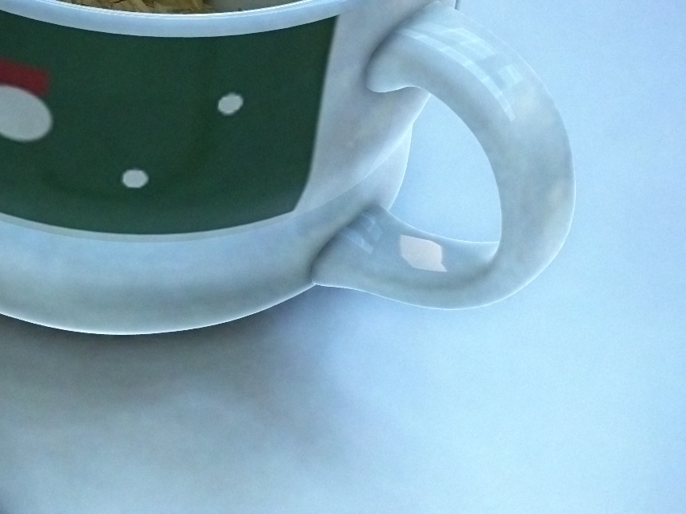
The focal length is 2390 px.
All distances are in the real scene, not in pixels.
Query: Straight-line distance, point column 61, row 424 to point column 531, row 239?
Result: 9.2 cm
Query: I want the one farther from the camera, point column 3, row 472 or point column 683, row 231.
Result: point column 683, row 231
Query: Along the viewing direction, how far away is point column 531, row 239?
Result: 38.9 cm
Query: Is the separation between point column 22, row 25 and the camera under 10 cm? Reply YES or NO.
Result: NO
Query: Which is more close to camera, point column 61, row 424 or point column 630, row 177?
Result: point column 61, row 424
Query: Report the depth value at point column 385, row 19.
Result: 38.2 cm
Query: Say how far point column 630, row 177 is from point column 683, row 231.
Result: 1.8 cm
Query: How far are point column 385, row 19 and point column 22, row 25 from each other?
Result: 5.9 cm
